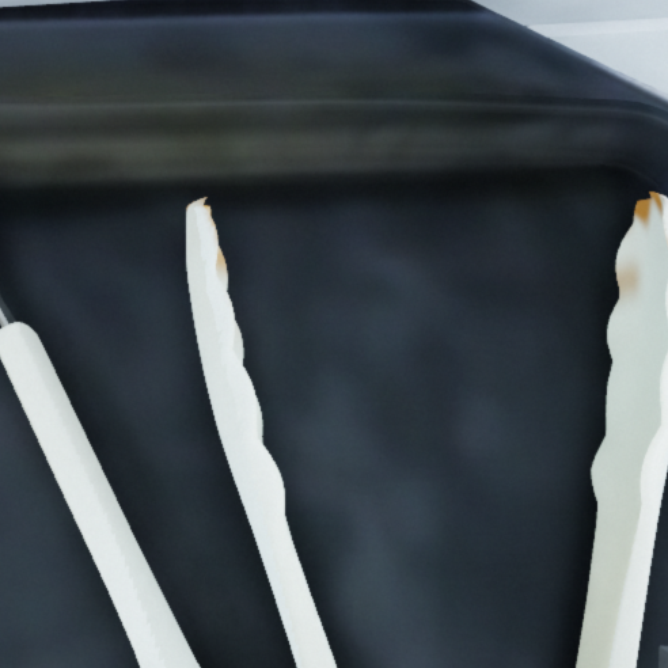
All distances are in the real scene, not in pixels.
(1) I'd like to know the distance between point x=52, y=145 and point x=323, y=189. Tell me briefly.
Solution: About 7.8 cm, straight-line.
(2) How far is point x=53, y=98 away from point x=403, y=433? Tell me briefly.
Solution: Around 13.1 cm.
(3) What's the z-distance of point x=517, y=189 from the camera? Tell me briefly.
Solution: Approximately 22.4 cm.
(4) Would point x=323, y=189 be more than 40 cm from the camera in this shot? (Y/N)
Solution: N.
